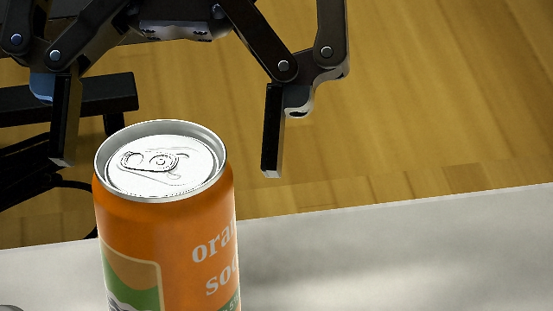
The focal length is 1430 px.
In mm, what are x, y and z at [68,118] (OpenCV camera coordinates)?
(-90, -16, 618)

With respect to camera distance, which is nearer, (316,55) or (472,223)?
(316,55)

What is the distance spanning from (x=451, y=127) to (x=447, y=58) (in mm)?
200

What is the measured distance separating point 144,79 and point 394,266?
1731 mm

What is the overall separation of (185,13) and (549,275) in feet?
0.701

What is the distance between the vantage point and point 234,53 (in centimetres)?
243.9

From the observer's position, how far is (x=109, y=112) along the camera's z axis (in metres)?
2.183

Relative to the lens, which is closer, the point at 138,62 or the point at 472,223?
the point at 472,223

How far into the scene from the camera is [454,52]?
2.422 metres

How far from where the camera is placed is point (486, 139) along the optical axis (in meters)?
2.219

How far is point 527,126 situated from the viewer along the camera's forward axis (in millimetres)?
2243

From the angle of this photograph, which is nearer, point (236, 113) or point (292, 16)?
point (236, 113)

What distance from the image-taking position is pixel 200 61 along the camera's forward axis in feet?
7.947

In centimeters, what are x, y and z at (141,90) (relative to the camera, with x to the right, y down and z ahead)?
(-22.2, -10.7, 235.8)

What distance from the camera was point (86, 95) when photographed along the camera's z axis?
217.7 cm

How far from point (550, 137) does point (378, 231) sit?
1.557 meters

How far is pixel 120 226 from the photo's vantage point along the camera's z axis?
577 millimetres
